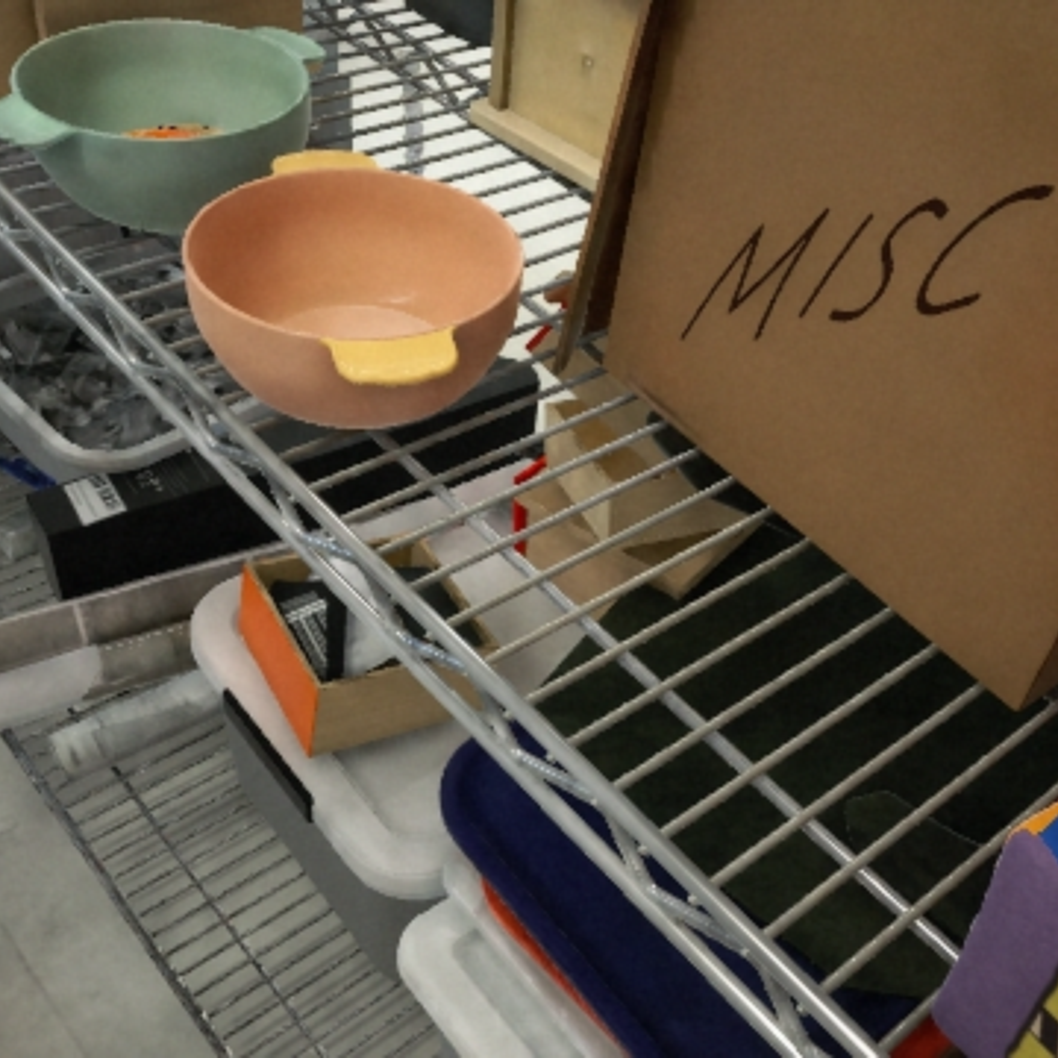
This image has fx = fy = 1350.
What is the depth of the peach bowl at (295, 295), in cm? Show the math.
Physical size ≈ 12.0 cm
Opposite edges: (185, 234), (502, 347)
Size in the image = √((502 − 185)² + (347 − 234)²) = 337 px
Distance = focal length × physical size / size in the image = 1350 × 12.0 / 337 = 48.1 cm
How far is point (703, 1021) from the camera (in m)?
0.71
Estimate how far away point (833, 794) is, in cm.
38.9
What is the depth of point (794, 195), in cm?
42.0
